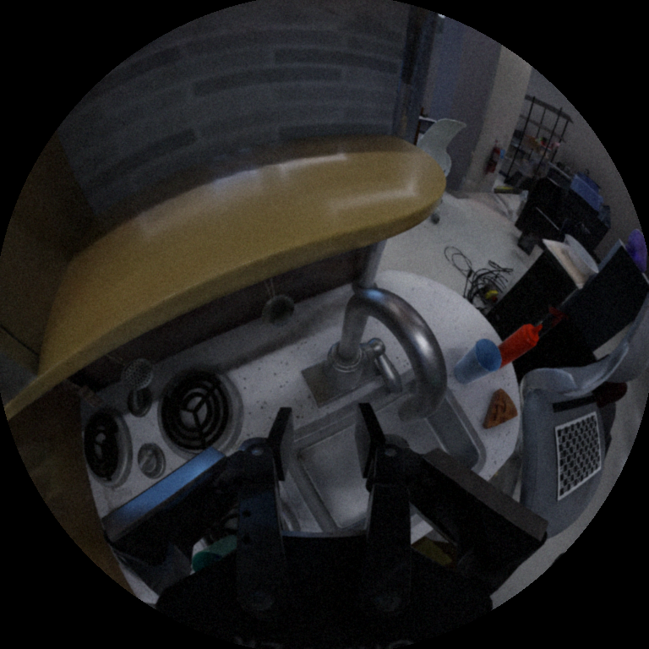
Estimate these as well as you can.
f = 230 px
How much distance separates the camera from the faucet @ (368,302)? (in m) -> 0.130 m.
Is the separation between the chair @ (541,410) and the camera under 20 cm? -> No.
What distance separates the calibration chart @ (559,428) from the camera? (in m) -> 0.311 m.
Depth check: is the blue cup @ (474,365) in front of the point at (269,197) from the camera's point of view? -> No.
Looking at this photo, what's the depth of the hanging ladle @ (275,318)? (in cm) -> 25.3 cm.
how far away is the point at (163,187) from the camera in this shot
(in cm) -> 9.7 cm.
